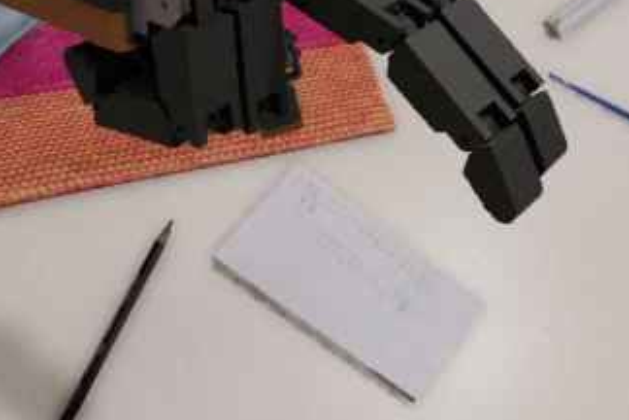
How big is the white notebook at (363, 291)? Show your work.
Real span ≈ 17.7 cm
Edges: (254, 211), (448, 354)
Apparent span = √((448 - 254)² + (354 - 211)²) = 241 px
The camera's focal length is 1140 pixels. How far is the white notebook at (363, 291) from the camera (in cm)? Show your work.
Depth = focal length · real span / apparent span = 1140 · 17.7 / 241 = 83.7 cm
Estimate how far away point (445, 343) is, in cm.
83.3
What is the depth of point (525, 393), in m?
0.837
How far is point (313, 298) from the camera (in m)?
0.827
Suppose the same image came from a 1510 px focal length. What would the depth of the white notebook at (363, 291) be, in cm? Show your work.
Depth = focal length · real span / apparent span = 1510 · 17.7 / 241 = 110.9 cm
